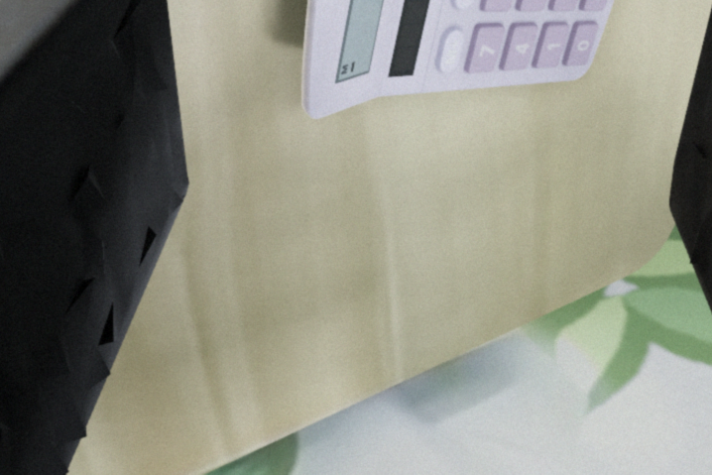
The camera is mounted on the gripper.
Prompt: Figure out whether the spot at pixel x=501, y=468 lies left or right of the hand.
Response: right

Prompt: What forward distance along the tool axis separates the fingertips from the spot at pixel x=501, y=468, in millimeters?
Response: 191 millimeters

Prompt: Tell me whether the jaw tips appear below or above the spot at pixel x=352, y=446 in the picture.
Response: above

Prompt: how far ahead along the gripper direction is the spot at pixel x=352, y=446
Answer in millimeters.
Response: 206 millimeters

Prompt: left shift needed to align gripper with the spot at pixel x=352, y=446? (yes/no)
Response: yes

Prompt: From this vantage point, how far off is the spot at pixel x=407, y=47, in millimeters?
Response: 272 millimeters

